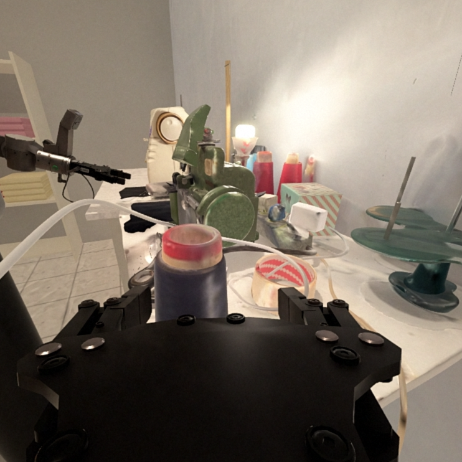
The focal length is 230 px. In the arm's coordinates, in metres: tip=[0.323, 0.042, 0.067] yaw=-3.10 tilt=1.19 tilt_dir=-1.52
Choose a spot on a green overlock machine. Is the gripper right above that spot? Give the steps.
Green overlock machine: at (230, 210)
Where the gripper would land: (215, 441)
Gap right in the picture: about 0.021 m
Gap up in the picture: about 0.260 m
Picture right, in the arm's axes = (cos(yaw), sin(yaw)) = (cos(-3.10), sin(-3.10)) = (-0.999, -0.042)
Picture up, in the arm's axes = (-sin(yaw), cos(yaw)) = (0.042, -0.999)
Move = gap right * picture right + gap up * picture up = 0.021 * (-0.999, -0.042) + 0.260 * (0.042, -0.999) = (-0.010, -0.261) m
Target = tip + move = (0.323, 0.042) + (-0.010, -0.261) = (0.313, -0.219) m
Length of the move = sqrt((-0.010)^2 + (-0.261)^2) = 0.261 m
Lined up (within 0.02 m)? 0.261 >= 0.02, so no
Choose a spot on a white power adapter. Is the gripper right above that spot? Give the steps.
White power adapter: at (297, 222)
Where the gripper would land: (215, 441)
Gap right in the picture: about 0.160 m
Gap up in the picture: about 0.327 m
Picture right, in the arm's axes = (cos(yaw), sin(yaw)) = (cos(-3.10), sin(-3.10)) = (-0.999, -0.042)
Picture up, in the arm's axes = (-sin(yaw), cos(yaw)) = (0.042, -0.999)
Move = gap right * picture right + gap up * picture up = 0.160 * (-0.999, -0.042) + 0.327 * (0.042, -0.999) = (-0.146, -0.333) m
Target = tip + move = (0.323, 0.042) + (-0.146, -0.333) = (0.177, -0.291) m
Length of the move = sqrt((-0.146)^2 + (-0.333)^2) = 0.364 m
Lined up (within 0.02 m)? 0.364 >= 0.02, so no
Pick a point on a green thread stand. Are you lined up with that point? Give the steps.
Green thread stand: at (421, 237)
Where the gripper would land: (215, 441)
Gap right in the picture: about 0.279 m
Gap up in the picture: about 0.183 m
Picture right, in the arm's axes = (cos(yaw), sin(yaw)) = (cos(-3.10), sin(-3.10)) = (-0.999, -0.042)
Picture up, in the arm's axes = (-sin(yaw), cos(yaw)) = (0.042, -0.999)
Move = gap right * picture right + gap up * picture up = 0.279 * (-0.999, -0.042) + 0.183 * (0.042, -0.999) = (-0.271, -0.195) m
Target = tip + move = (0.323, 0.042) + (-0.271, -0.195) = (0.052, -0.153) m
Length of the move = sqrt((-0.271)^2 + (-0.195)^2) = 0.334 m
Lined up (within 0.02 m)? 0.334 >= 0.02, so no
